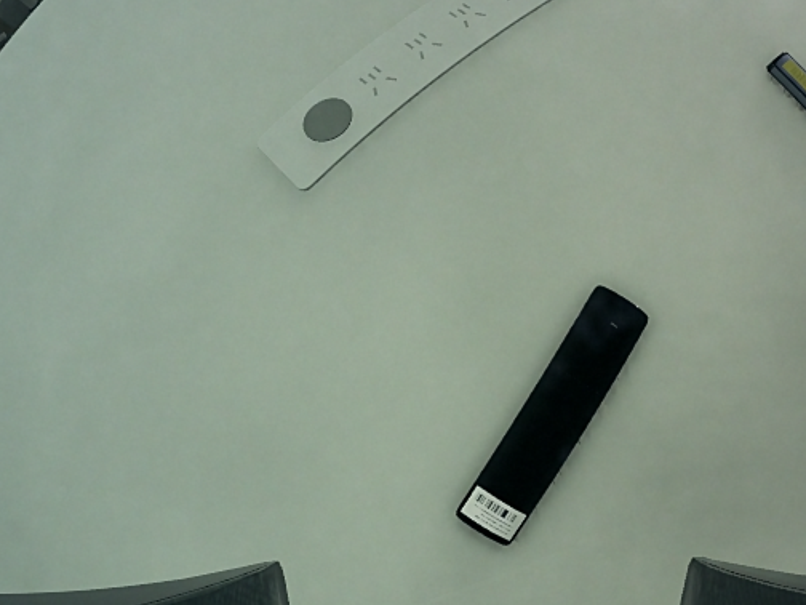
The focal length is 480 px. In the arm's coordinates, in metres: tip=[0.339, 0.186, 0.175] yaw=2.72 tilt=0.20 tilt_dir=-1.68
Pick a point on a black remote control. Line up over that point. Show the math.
Black remote control: at (554, 408)
Going straight down, the gripper lands at: (493, 466)
Error right in the picture ≈ 0.032 m
Error up in the picture ≈ 0.031 m
Picture right, in the arm's axes = (cos(yaw), sin(yaw)) = (cos(2.72), sin(2.72)) = (-0.912, 0.409)
Picture up, in the arm's axes = (-sin(yaw), cos(yaw)) = (-0.409, -0.912)
Move = error right × picture right + error up × picture up = 0.032 × (-0.912, 0.409) + 0.031 × (-0.409, -0.912) = (-0.042, -0.015) m
Goal = tip + move = (0.339, 0.186) + (-0.042, -0.015) = (0.297, 0.171) m
Distance to move = √((-0.042)² + (-0.015)²) = 0.045 m
Lined up before the move (within 0.02 m)? 0.045 ≥ 0.02, so no
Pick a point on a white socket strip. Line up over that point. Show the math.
White socket strip: at (448, 42)
Going straight down, the gripper lands at: (493, 466)
Error right in the picture ≈ -0.027 m
Error up in the picture ≈ 0.272 m
Picture right, in the arm's axes = (cos(yaw), sin(yaw)) = (cos(2.72), sin(2.72)) = (-0.912, 0.409)
Picture up, in the arm's axes = (-sin(yaw), cos(yaw)) = (-0.409, -0.912)
Move = error right × picture right + error up × picture up = -0.027 × (-0.912, 0.409) + 0.272 × (-0.409, -0.912) = (-0.087, -0.259) m
Goal = tip + move = (0.339, 0.186) + (-0.087, -0.259) = (0.252, -0.073) m
Distance to move = √((-0.087)² + (-0.259)²) = 0.273 m
Lined up before the move (within 0.02 m)? 0.273 ≥ 0.02, so no
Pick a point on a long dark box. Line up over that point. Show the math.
Long dark box: at (789, 74)
Going straight down, the gripper lands at: (493, 466)
Error right in the picture ≈ 0.220 m
Error up in the picture ≈ 0.264 m
Picture right, in the arm's axes = (cos(yaw), sin(yaw)) = (cos(2.72), sin(2.72)) = (-0.912, 0.409)
Picture up, in the arm's axes = (-sin(yaw), cos(yaw)) = (-0.409, -0.912)
Move = error right × picture right + error up × picture up = 0.220 × (-0.912, 0.409) + 0.264 × (-0.409, -0.912) = (-0.309, -0.151) m
Goal = tip + move = (0.339, 0.186) + (-0.309, -0.151) = (0.030, 0.035) m
Distance to move = √((-0.309)² + (-0.151)²) = 0.344 m
Lined up before the move (within 0.02 m)? 0.344 ≥ 0.02, so no
